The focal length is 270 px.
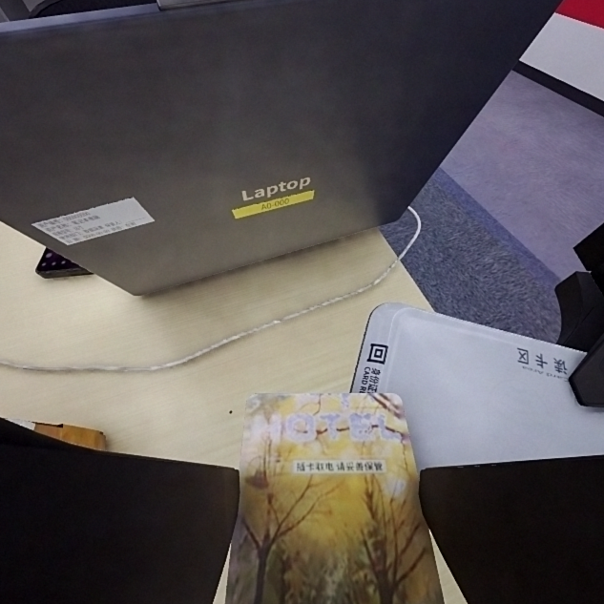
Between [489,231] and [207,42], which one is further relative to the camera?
[489,231]

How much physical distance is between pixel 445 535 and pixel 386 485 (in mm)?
18

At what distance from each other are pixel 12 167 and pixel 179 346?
19.4 centimetres

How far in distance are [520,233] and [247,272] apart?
158.7 cm

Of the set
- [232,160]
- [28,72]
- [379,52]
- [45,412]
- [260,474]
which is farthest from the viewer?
[45,412]

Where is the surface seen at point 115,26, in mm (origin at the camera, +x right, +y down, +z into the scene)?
(-72, -106, 103)

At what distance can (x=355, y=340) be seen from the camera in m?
0.293

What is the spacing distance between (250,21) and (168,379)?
0.912ft

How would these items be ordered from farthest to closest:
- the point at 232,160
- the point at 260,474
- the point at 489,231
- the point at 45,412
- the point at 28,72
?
the point at 489,231 → the point at 45,412 → the point at 232,160 → the point at 28,72 → the point at 260,474

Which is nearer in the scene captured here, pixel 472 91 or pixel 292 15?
pixel 292 15

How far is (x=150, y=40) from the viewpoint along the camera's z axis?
0.110 meters

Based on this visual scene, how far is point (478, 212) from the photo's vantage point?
1444mm

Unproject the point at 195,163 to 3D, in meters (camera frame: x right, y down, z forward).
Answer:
(-0.069, -0.088, 0.173)

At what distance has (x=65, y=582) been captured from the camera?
23mm

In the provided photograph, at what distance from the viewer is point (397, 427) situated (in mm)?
88

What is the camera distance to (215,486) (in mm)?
57

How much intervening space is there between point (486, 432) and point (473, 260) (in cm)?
140.1

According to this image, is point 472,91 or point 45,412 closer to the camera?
point 472,91

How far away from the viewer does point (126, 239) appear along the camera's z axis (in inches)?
8.55

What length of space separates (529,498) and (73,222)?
0.252 meters

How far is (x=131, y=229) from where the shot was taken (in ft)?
0.685

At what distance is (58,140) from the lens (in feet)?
0.436

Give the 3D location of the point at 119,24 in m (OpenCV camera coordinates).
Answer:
(-0.070, -0.106, 0.103)
